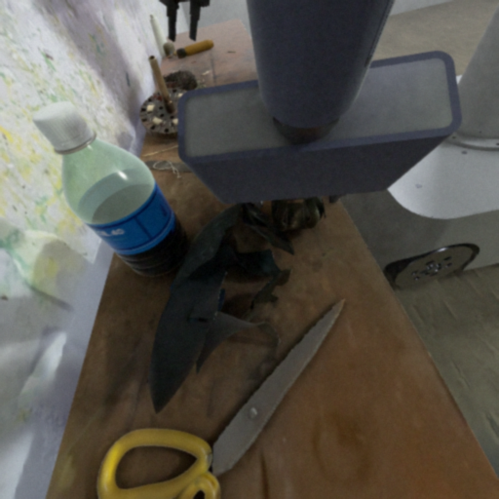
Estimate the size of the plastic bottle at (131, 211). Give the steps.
Real size ≈ 15.1 cm
Edge pixels: (69, 149), (182, 261)
Apparent size = √((182 − 69)² + (261 − 149)²) = 159 px
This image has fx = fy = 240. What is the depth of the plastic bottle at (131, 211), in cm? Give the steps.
Depth = focal length × real size ÷ apparent size = 240 × 15.1 ÷ 159 = 22.8 cm
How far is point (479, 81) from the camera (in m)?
0.526
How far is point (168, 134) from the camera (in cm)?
48.3
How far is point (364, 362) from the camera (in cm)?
20.7
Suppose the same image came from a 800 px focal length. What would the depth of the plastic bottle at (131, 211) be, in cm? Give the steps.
Depth = focal length × real size ÷ apparent size = 800 × 15.1 ÷ 159 = 76.0 cm
